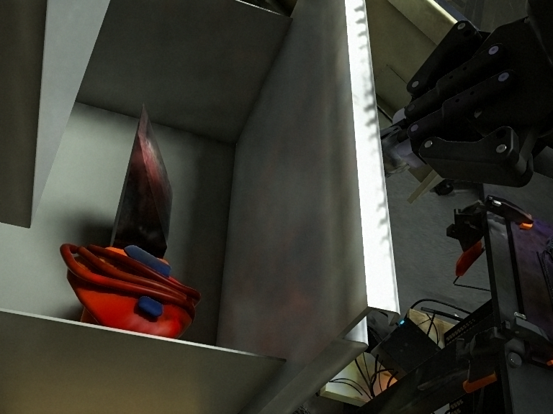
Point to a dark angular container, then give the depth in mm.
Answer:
(140, 225), 497 mm

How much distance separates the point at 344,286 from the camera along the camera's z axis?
0.299m

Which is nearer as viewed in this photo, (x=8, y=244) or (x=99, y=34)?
(x=8, y=244)

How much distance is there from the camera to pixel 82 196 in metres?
0.590

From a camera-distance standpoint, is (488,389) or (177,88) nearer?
(177,88)

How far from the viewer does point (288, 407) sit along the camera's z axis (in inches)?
14.62

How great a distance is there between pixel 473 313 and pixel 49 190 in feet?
4.256

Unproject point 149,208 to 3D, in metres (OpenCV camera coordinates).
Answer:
(-0.106, 0.001, 0.495)

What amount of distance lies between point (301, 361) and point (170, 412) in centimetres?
14.6

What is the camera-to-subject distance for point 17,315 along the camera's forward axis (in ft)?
1.036

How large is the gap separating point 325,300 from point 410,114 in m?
0.131

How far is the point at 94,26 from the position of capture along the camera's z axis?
0.914ft

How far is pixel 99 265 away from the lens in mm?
407

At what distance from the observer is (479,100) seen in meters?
0.332

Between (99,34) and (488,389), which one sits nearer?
(99,34)

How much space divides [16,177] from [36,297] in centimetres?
34.2

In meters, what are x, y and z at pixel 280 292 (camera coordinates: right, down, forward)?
(0.003, 0.057, 0.398)

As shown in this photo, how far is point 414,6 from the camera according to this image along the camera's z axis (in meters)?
0.567
